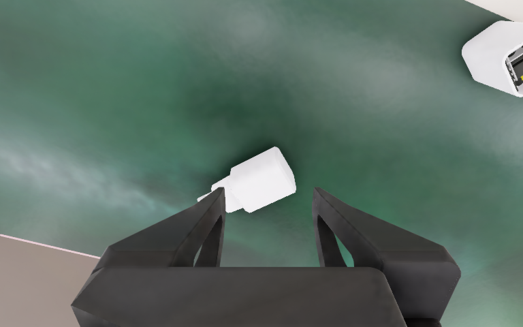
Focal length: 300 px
**Question:** Work out how far left or right the spot at pixel column 262, row 169 is from the claw. I need it in inches. Answer in JSON. Positive means right.
**Answer:** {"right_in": -0.1}

**Question:** From the tips of the fingers, how far forward along the approach axis is the spot at pixel column 488, row 73 (inches)? Answer in JSON.
**Answer:** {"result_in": 4.0}

**Question:** In your own frame, how far and which ways do you need to move to touch the spot at pixel column 489, row 79 (inches)? Answer in JSON. Use signs: + is right and up and forward.
**Answer:** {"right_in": 6.5, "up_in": 1.3, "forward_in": 4.1}

